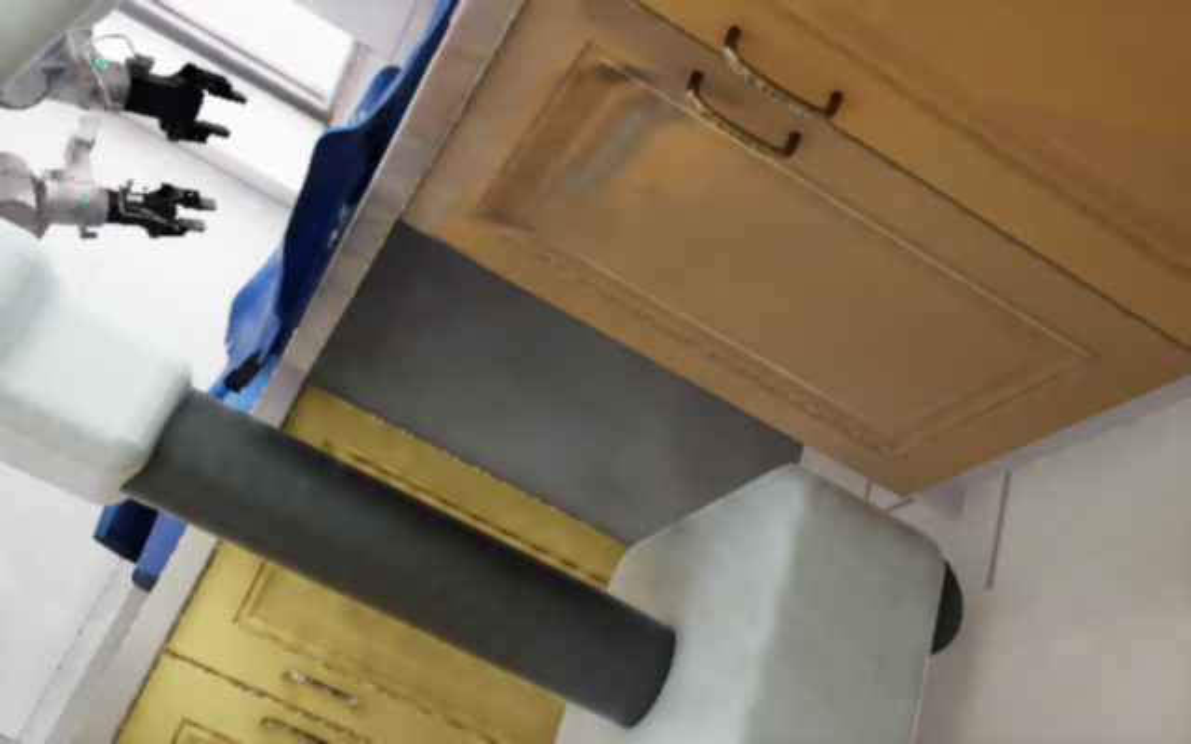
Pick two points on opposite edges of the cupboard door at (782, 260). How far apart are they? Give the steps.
Actual span ≈ 66.7 cm
Endpoints: (476, 86), (1071, 425)
Span in pixels = √((1071 − 476)² + (425 − 86)²) = 685 px
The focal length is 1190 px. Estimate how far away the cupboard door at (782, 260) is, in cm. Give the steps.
Distance from the camera = focal length × actual span / span in pixels = 1190 × 66.7 / 685 = 115.9 cm
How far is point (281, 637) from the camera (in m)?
1.50
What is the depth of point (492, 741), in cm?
155.9
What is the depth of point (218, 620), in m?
1.47
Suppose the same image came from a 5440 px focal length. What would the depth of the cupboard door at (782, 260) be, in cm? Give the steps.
Distance from the camera = focal length × actual span / span in pixels = 5440 × 66.7 / 685 = 529.7 cm
